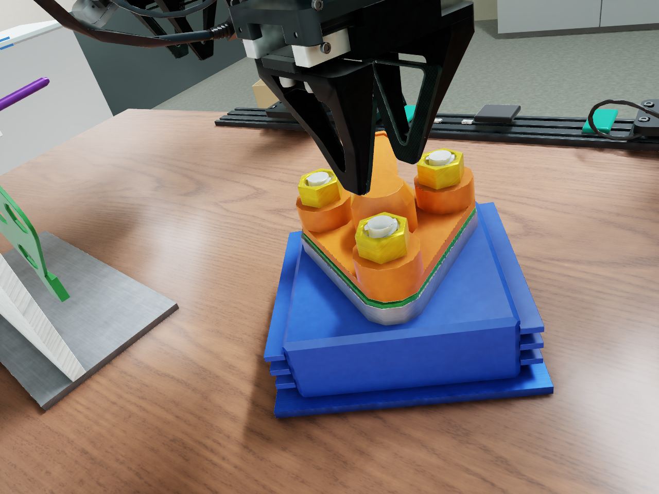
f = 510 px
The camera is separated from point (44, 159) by 94 cm.
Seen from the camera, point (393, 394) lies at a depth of 34 cm.
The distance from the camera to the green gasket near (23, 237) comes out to 40 cm.
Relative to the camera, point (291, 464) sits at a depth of 32 cm.
